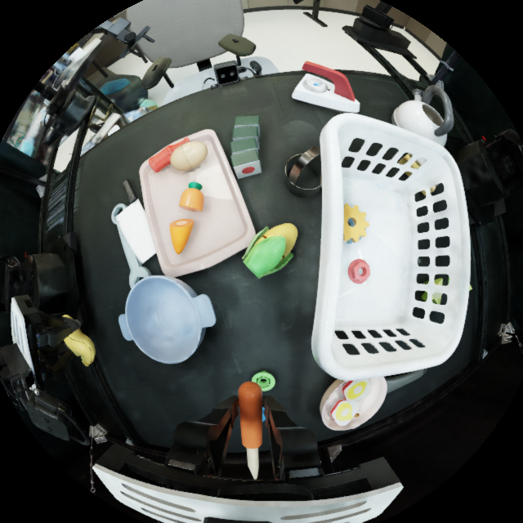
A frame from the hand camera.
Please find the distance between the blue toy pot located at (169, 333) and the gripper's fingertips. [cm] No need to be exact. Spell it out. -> Eighteen centimetres
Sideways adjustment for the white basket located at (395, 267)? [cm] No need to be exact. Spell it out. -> Twenty-one centimetres to the right
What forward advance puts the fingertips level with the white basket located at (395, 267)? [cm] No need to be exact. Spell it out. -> Nine centimetres
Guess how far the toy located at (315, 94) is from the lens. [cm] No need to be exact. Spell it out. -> Twenty-five centimetres
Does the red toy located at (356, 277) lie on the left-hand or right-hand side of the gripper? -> Right
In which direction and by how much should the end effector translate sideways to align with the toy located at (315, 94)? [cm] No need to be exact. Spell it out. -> Ten centimetres to the right
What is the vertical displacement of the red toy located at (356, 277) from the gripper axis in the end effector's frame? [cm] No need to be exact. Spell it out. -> Eleven centimetres up
